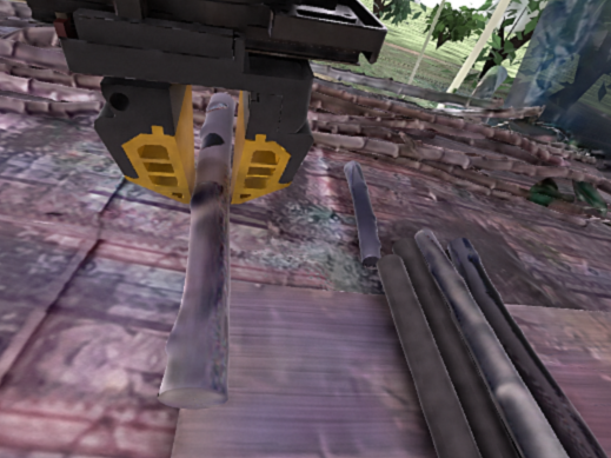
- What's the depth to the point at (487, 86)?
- 116.1 cm.
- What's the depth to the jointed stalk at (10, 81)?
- 38.0 cm.
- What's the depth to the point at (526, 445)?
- 18.6 cm.
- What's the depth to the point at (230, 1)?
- 8.0 cm.
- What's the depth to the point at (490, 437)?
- 19.6 cm.
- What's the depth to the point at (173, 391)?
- 9.9 cm.
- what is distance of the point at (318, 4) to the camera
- 10.7 cm.
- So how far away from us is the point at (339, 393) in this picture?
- 20.8 cm.
